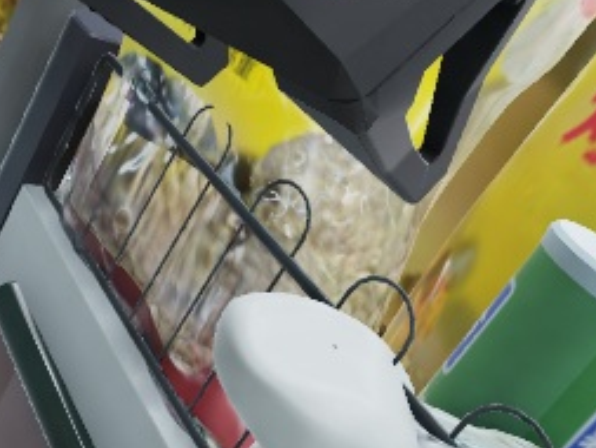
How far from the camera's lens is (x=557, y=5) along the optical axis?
34.9 centimetres

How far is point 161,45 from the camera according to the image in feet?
0.70

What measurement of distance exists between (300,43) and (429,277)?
38.7 cm

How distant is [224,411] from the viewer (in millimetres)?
375

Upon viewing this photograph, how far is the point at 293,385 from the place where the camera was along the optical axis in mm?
250

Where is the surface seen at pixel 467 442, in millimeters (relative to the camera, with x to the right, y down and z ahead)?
(64, 83, 275)

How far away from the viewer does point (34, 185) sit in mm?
488

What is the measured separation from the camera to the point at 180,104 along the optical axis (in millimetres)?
394

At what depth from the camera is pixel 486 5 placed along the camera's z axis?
117mm

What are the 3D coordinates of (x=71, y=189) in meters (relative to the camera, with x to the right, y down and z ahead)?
(-0.157, -0.024, 0.455)

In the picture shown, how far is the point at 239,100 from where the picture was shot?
13.94 inches

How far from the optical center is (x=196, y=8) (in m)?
0.12

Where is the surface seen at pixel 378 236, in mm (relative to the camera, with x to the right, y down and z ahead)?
(43, 6, 388)
